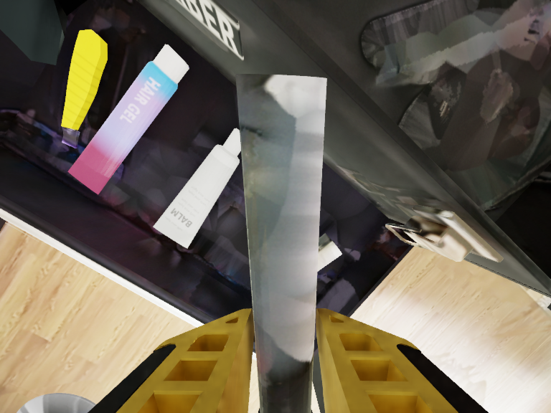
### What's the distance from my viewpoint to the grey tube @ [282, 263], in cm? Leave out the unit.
7.3

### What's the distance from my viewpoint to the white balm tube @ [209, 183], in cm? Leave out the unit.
19.1

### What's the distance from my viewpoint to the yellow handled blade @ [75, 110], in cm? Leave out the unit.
18.0

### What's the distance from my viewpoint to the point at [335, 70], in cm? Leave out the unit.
8.3

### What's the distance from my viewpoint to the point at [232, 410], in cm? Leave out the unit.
4.9

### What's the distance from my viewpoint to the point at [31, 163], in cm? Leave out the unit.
19.2

